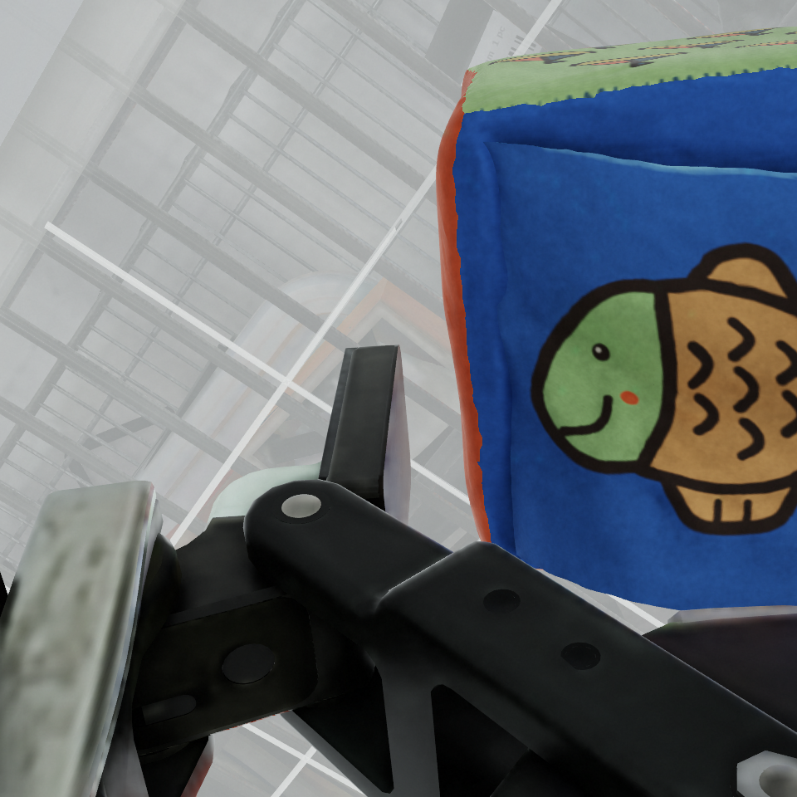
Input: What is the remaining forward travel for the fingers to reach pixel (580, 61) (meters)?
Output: 0.029m along the approach axis.
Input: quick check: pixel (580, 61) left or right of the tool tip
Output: Pixel (580, 61)? left.
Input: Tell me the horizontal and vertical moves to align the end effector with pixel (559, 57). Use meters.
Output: 0.018m to the left and 0.035m up to line up with pixel (559, 57).
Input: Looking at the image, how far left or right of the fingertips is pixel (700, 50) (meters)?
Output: Something like 0.003m to the right.
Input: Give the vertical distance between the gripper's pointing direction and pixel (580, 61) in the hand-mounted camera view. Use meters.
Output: I'd say 0.037m up.
